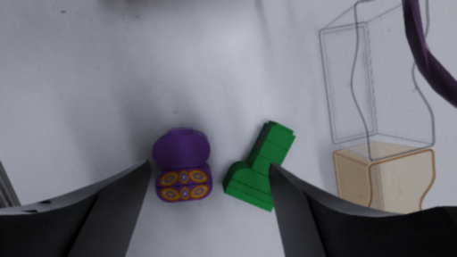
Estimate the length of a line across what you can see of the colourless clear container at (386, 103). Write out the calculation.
Real size: about 16.3 cm
Edge pixels: (352, 5), (390, 156)
Apparent size = sqrt((390 - 352)^2 + (156 - 5)^2) = 156 px
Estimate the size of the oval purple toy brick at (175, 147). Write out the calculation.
Real size: about 6.3 cm
Edge pixels: (151, 150), (209, 145)
Apparent size = sqrt((209 - 151)^2 + (150 - 145)^2) = 58 px
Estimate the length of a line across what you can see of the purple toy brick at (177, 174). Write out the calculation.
Real size: about 6.0 cm
Edge pixels: (157, 177), (211, 171)
Apparent size = sqrt((211 - 157)^2 + (177 - 171)^2) = 54 px
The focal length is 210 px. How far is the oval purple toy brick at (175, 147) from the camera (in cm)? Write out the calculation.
Distance = focal length * real size / apparent size = 210 * 6.3 / 58 = 22.8 cm
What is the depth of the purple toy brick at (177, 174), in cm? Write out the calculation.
Distance = focal length * real size / apparent size = 210 * 6.0 / 54 = 23.3 cm
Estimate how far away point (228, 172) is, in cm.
26.8
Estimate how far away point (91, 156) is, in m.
0.250
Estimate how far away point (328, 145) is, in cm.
28.9
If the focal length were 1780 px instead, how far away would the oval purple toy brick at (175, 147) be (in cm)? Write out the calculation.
Distance = focal length * real size / apparent size = 1780 * 6.3 / 58 = 193.3 cm
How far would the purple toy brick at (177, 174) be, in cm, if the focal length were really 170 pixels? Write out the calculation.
Distance = focal length * real size / apparent size = 170 * 6.0 / 54 = 18.9 cm
